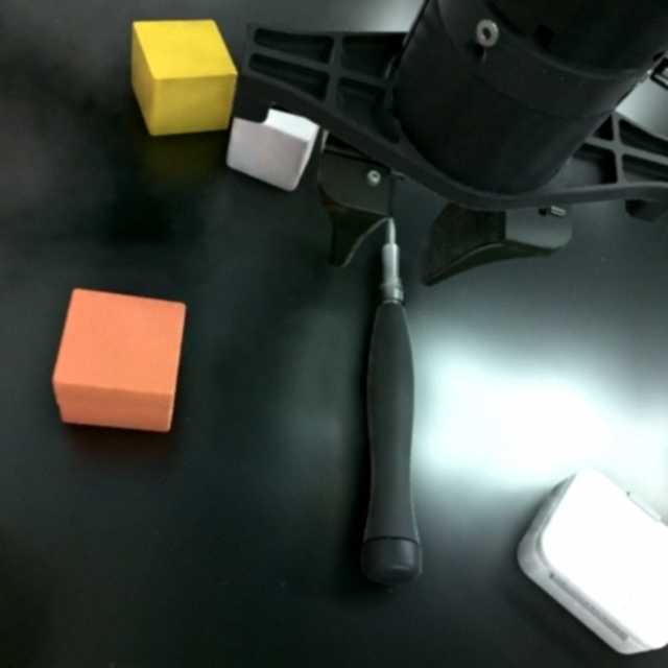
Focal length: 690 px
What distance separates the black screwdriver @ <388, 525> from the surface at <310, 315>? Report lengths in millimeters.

approx. 91 millimeters

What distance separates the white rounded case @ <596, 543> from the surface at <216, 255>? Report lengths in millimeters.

approx. 176 millimeters

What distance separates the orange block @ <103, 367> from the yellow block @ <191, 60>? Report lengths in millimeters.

approx. 147 millimeters

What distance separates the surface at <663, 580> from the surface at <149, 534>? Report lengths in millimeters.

approx. 172 millimeters

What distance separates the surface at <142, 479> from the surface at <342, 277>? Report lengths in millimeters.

approx. 116 millimeters

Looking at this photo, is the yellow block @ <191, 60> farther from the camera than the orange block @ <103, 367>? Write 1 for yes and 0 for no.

1

